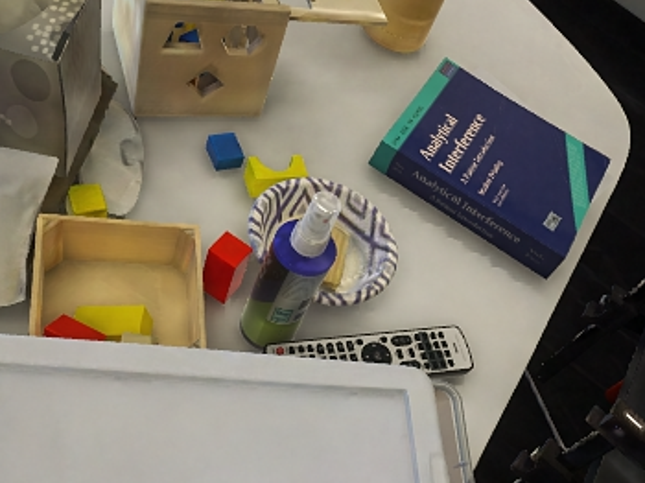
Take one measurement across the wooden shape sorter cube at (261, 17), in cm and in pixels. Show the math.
Real size ~ 27.6 cm
Edge pixels: (112, 9), (378, 25)
Size in the image = sqrt((378 - 112)**2 + (25 - 9)**2) = 266 px
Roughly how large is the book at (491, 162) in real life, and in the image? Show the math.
Real size ~ 23.5 cm
Edge pixels: (407, 108), (582, 221)
Size in the image = sqrt((582 - 407)**2 + (221 - 108)**2) = 208 px
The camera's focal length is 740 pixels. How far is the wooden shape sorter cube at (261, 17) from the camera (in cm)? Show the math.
Distance = focal length * real size / size in the image = 740 * 27.6 / 266 = 76.8 cm
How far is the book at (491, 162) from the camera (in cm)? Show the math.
Distance = focal length * real size / size in the image = 740 * 23.5 / 208 = 83.6 cm
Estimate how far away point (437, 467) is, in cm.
52.5
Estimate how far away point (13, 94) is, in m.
0.566
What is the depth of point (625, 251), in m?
2.058
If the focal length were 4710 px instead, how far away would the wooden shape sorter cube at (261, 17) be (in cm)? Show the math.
Distance = focal length * real size / size in the image = 4710 * 27.6 / 266 = 488.7 cm
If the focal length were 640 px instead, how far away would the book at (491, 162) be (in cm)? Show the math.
Distance = focal length * real size / size in the image = 640 * 23.5 / 208 = 72.3 cm
